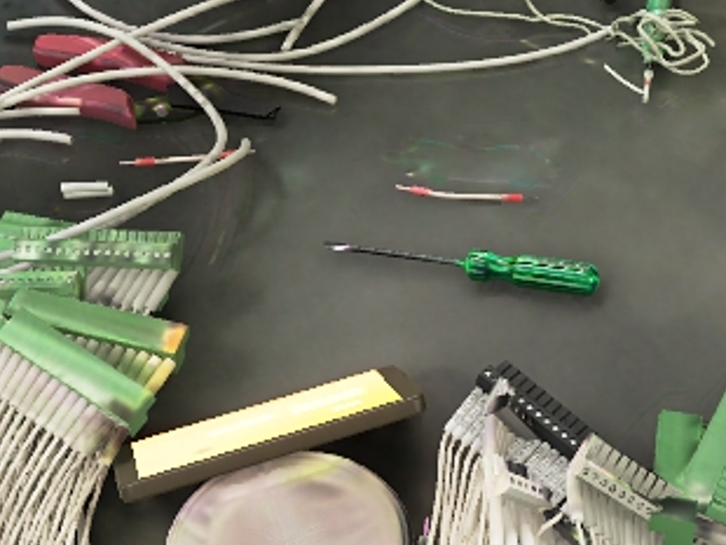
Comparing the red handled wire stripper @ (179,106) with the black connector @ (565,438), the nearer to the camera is the black connector.
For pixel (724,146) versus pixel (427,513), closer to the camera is pixel (427,513).
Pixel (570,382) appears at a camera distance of 93.1 cm.
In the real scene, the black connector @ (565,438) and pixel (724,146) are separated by 26.2 cm, point to point.
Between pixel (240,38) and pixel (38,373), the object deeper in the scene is pixel (240,38).
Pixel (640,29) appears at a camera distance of 106.4 cm.
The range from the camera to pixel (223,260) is 101.2 cm.
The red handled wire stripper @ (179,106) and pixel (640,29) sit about 26.1 cm from each other.
